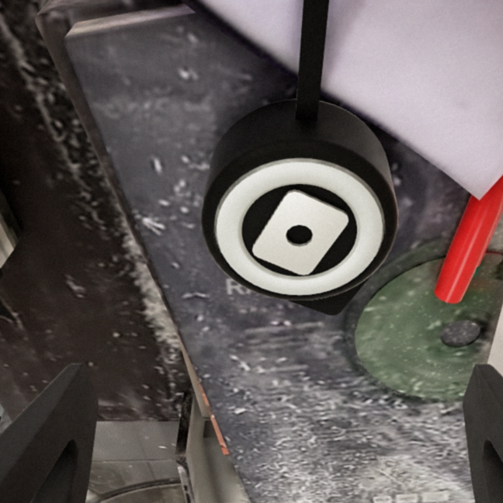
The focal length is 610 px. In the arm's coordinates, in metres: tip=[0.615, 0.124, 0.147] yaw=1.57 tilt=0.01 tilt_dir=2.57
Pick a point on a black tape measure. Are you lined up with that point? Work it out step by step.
Black tape measure: pixel (291, 227)
Going straight down, the gripper lands at: (281, 213)
Offset right in the image ≈ 0.003 m
Offset up in the image ≈ -0.006 m
Image right, in the arm's axes = (cos(yaw), sin(yaw)) = (cos(1.57), sin(1.57)) = (0.001, 1.000)
Image up, in the arm's axes = (-sin(yaw), cos(yaw)) = (-1.000, 0.001)
Move = offset right × image right + offset up × image up = 0.003 × (0.001, 1.000) + (-0.006) × (-1.000, 0.001) = (0.006, 0.003) m
Goal = tip + move = (0.615, 0.124) + (0.006, 0.003) = (0.621, 0.127) m
Length of the move = √(0.006² + 0.003²) = 0.007 m
Lined up (within 0.02 m)? 0.007 < 0.02, so yes
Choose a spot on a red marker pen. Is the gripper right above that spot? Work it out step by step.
Red marker pen: pixel (481, 223)
Going straight down, the gripper lands at: (281, 213)
Offset right in the image ≈ 0.065 m
Offset up in the image ≈ -0.019 m
Image right, in the arm's axes = (cos(yaw), sin(yaw)) = (cos(1.57), sin(1.57)) = (0.001, 1.000)
Image up, in the arm's axes = (-sin(yaw), cos(yaw)) = (-1.000, 0.001)
Move = offset right × image right + offset up × image up = 0.065 × (0.001, 1.000) + (-0.019) × (-1.000, 0.001) = (0.019, 0.065) m
Goal = tip + move = (0.615, 0.124) + (0.019, 0.065) = (0.634, 0.189) m
Length of the move = √(0.019² + 0.065²) = 0.068 m
Lined up (within 0.02 m)? 0.068 ≥ 0.02, so no
